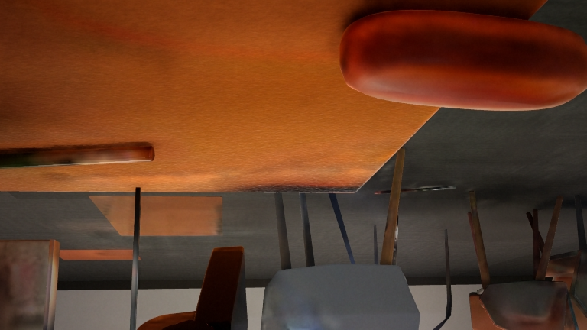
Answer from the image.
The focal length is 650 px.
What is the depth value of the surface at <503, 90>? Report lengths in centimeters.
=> around 20.8 cm
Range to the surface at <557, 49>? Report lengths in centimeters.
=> around 20.4 cm
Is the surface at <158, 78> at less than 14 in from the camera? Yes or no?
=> yes
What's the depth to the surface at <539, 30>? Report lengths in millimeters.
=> around 203 mm
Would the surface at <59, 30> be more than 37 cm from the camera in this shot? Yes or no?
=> no
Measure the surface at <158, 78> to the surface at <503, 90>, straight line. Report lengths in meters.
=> around 0.124 m
